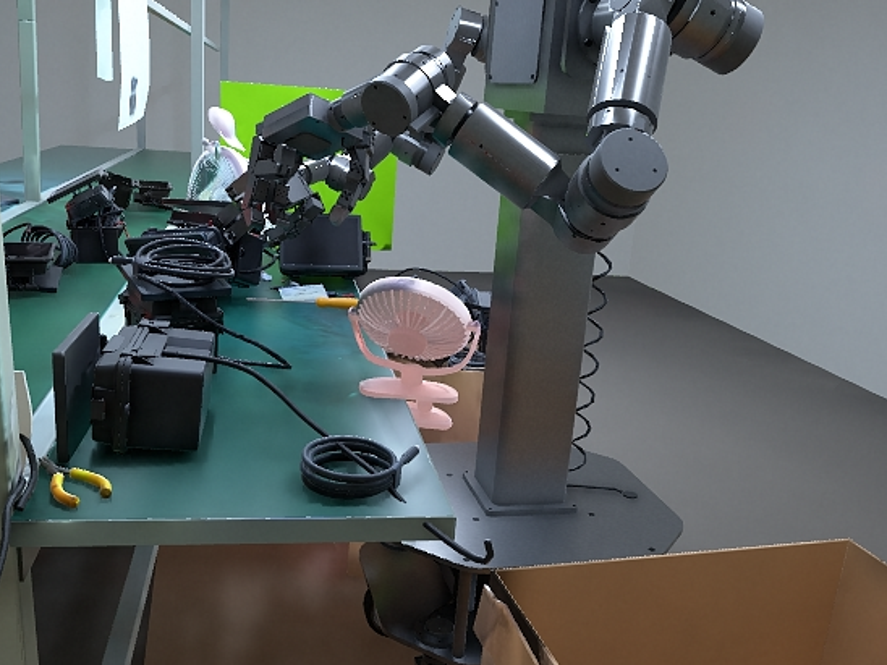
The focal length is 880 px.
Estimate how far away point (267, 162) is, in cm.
117.4
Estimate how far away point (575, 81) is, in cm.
130.5
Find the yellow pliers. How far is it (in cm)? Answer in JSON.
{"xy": [57, 471], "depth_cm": 85.7}
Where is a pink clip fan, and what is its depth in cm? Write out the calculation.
Pixel: (432, 324)
Edges: (390, 397), (427, 281)
Size in the image = √((427 - 390)² + (397 - 281)²) = 122 px
True size ≈ 16.3 cm
Distance = focal length · true size / size in the image = 880 · 16.3 / 122 = 117.6 cm
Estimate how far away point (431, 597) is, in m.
1.627
